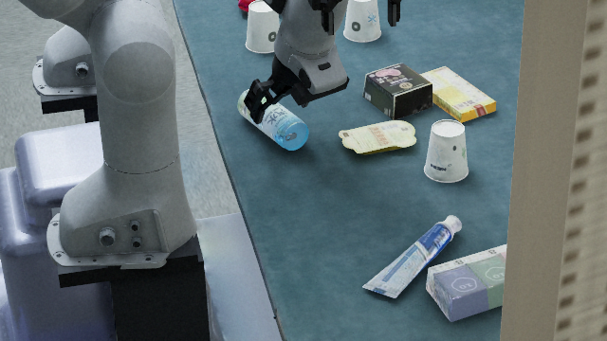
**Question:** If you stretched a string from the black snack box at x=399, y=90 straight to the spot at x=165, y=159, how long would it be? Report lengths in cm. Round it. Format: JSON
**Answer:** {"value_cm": 55}

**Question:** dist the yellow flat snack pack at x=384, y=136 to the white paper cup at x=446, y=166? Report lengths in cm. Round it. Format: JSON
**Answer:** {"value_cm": 15}

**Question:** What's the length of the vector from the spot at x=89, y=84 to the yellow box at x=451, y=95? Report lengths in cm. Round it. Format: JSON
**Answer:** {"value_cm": 63}

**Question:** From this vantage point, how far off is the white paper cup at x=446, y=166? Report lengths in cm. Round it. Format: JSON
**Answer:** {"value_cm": 219}

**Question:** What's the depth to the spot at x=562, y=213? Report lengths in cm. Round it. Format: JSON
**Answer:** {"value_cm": 87}

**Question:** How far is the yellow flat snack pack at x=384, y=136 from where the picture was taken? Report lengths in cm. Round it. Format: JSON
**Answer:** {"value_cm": 230}

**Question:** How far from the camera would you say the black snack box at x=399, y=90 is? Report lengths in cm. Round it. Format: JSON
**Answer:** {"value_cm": 236}

